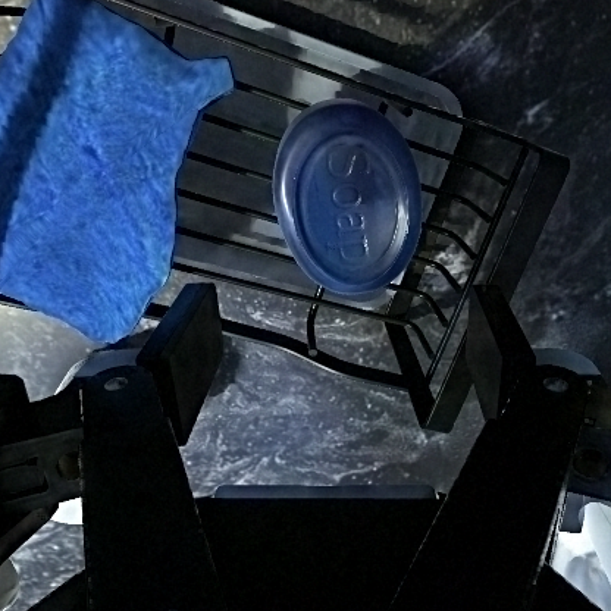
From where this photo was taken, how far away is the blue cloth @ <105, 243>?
19.8 cm
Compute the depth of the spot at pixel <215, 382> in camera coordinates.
30.7 cm
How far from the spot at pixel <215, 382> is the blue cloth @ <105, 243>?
12.6 cm
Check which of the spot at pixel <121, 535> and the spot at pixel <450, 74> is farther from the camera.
the spot at pixel <450, 74>
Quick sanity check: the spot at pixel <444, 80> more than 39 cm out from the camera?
no
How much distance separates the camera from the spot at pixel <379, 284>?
21.8 cm
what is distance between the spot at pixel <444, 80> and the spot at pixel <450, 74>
0.4 cm
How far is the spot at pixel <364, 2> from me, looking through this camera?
22.9 cm
